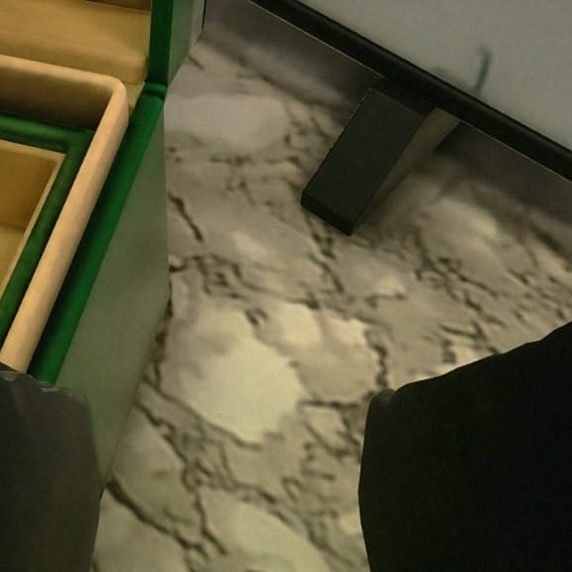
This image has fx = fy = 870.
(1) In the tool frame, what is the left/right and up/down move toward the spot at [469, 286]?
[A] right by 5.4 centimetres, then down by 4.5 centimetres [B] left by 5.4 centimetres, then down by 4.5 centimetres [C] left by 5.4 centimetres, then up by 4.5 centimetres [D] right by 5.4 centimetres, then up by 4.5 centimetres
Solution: [A]
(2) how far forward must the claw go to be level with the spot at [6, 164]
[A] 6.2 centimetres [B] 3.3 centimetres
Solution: [A]
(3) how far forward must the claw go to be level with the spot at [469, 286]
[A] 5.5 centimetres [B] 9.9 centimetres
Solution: [B]
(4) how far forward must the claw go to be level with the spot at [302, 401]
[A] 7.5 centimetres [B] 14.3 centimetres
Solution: [A]
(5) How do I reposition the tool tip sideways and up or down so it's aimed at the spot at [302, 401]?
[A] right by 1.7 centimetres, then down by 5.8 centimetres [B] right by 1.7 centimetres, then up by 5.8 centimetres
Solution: [A]
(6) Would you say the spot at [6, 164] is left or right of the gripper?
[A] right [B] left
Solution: [B]
